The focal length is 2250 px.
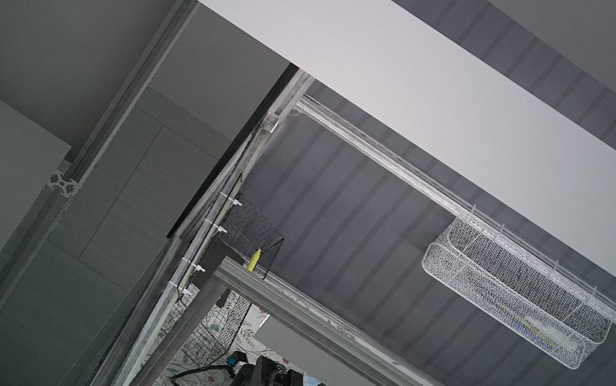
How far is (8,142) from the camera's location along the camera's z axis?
4.835 m

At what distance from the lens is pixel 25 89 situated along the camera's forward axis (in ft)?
16.047

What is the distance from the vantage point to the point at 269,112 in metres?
4.658

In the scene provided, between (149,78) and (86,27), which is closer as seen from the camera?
(149,78)

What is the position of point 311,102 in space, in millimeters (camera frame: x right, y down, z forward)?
(7, -185, 4639)

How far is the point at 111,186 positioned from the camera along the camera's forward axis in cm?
597.0

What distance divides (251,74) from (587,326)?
163.9 cm

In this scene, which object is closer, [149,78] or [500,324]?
[149,78]

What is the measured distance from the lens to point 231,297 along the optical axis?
4.865 m

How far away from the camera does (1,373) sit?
17.812 ft

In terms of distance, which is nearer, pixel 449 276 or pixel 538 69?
pixel 538 69

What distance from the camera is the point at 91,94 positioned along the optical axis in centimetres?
483.7

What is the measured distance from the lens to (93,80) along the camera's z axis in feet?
15.789

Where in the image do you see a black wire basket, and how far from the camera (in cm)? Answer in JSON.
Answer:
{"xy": [221, 228], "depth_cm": 442.1}

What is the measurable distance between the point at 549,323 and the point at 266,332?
1356mm

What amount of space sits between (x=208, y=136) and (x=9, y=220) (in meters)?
1.604

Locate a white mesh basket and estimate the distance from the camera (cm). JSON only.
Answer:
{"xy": [506, 290], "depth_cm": 476.0}

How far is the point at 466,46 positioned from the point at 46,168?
0.989 meters

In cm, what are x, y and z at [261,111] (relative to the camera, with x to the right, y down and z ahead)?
(-9.7, -17.0, 471.4)
